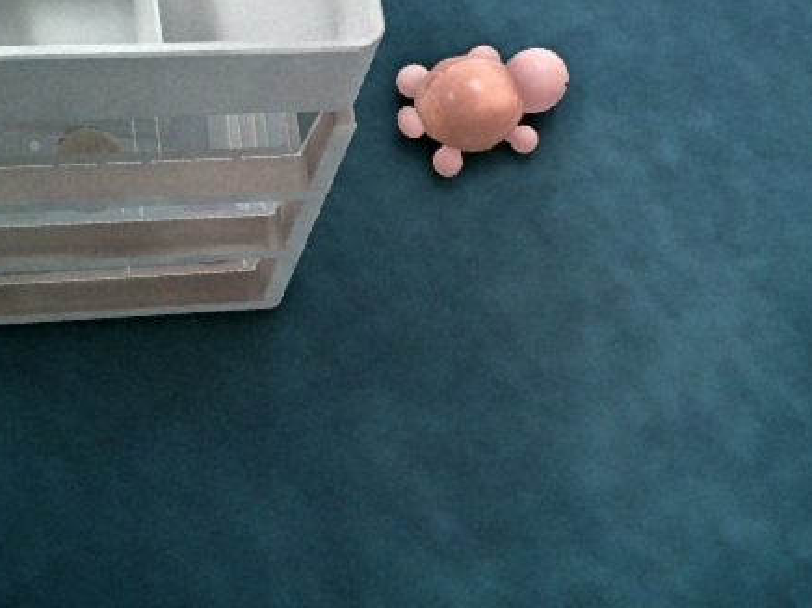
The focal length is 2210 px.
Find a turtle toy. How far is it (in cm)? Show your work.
Position in the image: (454, 116)
Edge pixels: (401, 128), (566, 84)
Span in pixels = √((566 − 401)² + (128 − 84)²) = 171 px
Actual span ≈ 8.3 cm
Depth = focal length × actual span ÷ span in pixels = 2210 × 8.3 ÷ 171 = 107.3 cm
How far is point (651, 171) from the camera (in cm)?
108.3
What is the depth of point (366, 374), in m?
0.999
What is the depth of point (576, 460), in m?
1.009
